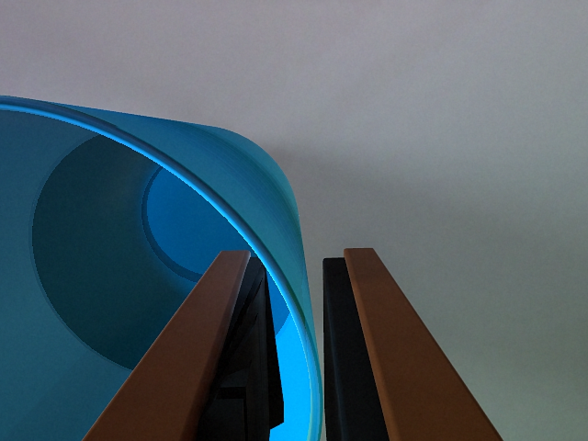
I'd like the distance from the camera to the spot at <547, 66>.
roughly 12cm

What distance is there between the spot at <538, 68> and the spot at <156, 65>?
roughly 10cm

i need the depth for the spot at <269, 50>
roughly 13cm

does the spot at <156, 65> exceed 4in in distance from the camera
yes

